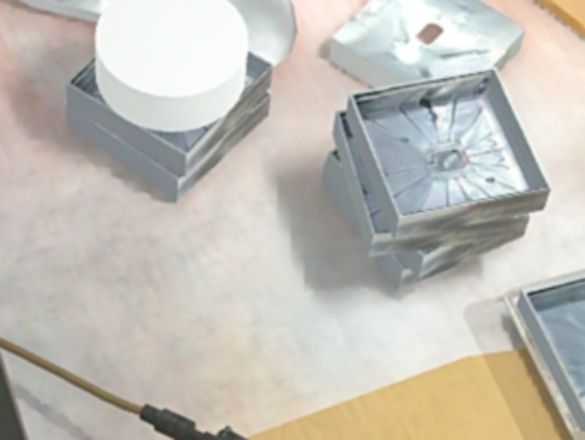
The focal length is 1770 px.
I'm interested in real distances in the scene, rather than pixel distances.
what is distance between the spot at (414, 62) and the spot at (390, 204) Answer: Measured in 3D, the distance from the spot at (414, 62) to the spot at (390, 204) is 0.25 metres.
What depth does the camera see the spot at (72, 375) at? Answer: The depth of the spot at (72, 375) is 1.40 metres.
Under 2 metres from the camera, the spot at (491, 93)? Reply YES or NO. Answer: YES
